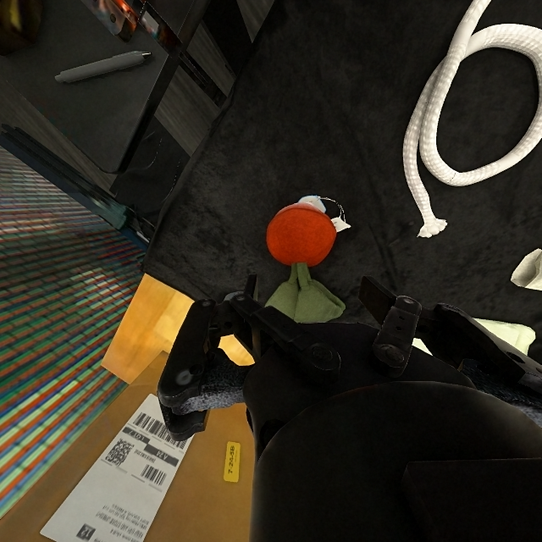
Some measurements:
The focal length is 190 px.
camera to the spot at (502, 113) distance pls
a: 11 centimetres
b: 20 centimetres
b
Out of the white rope at (529, 36) and the spot at (62, 69), which is closer in?
a: the white rope at (529, 36)
b: the spot at (62, 69)
a
Does the gap between the lens and the spot at (326, 196) exceed 60 centimetres?
a: Yes
b: No
b
how far away is the pen at (126, 62) from the camera in this shot
a: 48 centimetres
b: 22 centimetres
c: 11 centimetres
b
depth from camera for the spot at (469, 375)
a: 4 centimetres
b: 7 centimetres
b
How far away does the spot at (355, 254) sit from the point where this was shot?
a: 3 centimetres
b: 27 centimetres
c: 13 centimetres
d: 6 centimetres
b
